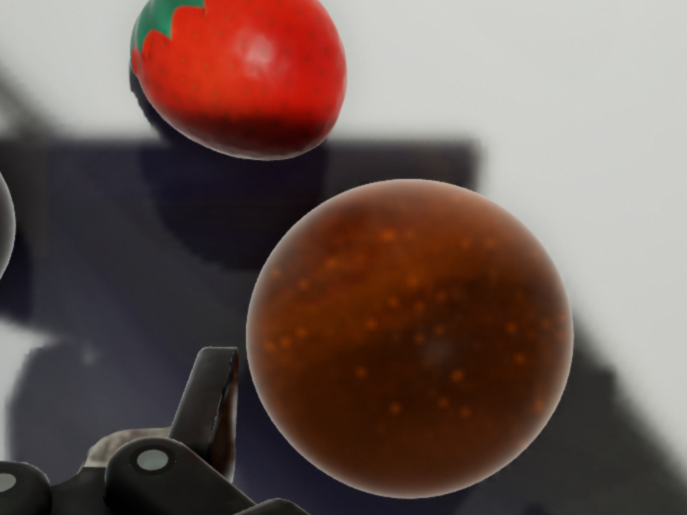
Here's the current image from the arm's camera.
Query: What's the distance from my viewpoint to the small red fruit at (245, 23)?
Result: 16.4 cm
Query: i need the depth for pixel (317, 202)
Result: 21.8 cm
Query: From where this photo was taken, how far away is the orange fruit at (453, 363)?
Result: 15.7 cm
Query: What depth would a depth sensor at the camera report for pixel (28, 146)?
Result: 21.4 cm
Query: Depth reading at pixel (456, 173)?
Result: 21.6 cm
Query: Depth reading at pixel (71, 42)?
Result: 20.6 cm
